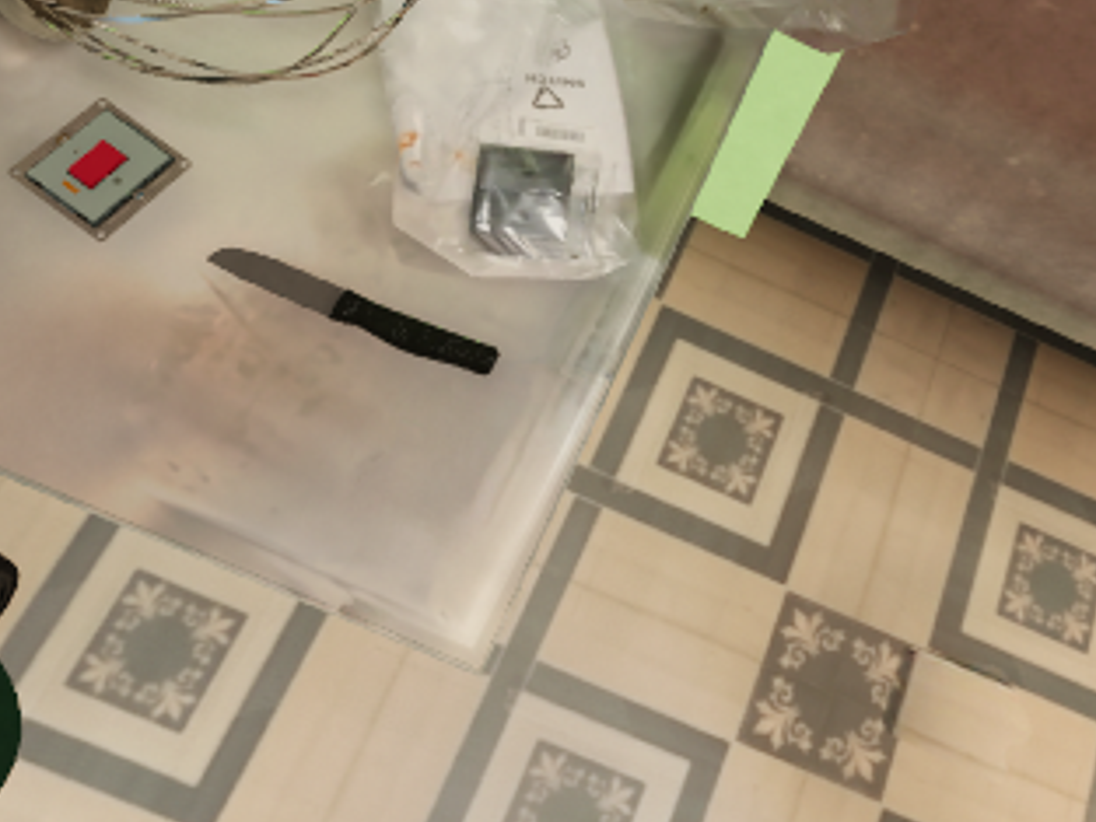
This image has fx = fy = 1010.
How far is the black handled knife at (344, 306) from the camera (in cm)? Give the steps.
Physical size ≈ 21.1 cm
Opposite edges: (213, 255), (493, 366)
Size in pixels = √((493 − 213)² + (366 − 255)²) = 301 px
Depth = focal length × physical size / size in pixels = 1010 × 21.1 / 301 = 70.8 cm
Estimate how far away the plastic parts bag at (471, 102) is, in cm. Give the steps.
Physical size ≈ 18.4 cm
Opposite edges: (389, 110), (619, 90)
Size in pixels = √((619 − 389)² + (110 − 90)²) = 231 px
Depth = focal length × physical size / size in pixels = 1010 × 18.4 / 231 = 80.5 cm
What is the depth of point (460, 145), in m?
0.780
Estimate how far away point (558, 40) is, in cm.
82.1
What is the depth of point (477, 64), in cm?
80.0
